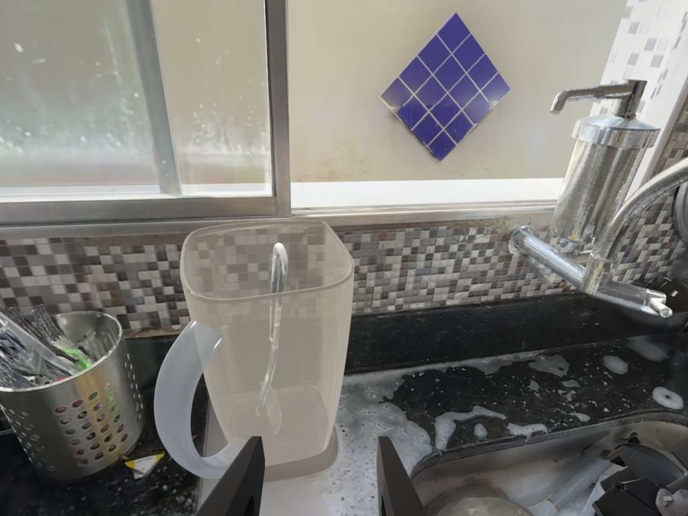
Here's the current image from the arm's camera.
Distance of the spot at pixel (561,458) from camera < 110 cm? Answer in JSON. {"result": true}
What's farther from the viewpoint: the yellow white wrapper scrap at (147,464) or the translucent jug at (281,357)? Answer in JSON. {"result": "yellow white wrapper scrap"}
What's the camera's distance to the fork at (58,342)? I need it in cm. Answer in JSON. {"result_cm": 39.3}
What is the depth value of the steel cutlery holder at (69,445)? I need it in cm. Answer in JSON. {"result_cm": 36.1}
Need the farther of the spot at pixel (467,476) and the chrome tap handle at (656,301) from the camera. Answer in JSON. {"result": "spot at pixel (467,476)"}
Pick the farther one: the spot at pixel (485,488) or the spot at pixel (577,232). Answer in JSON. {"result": "spot at pixel (485,488)"}
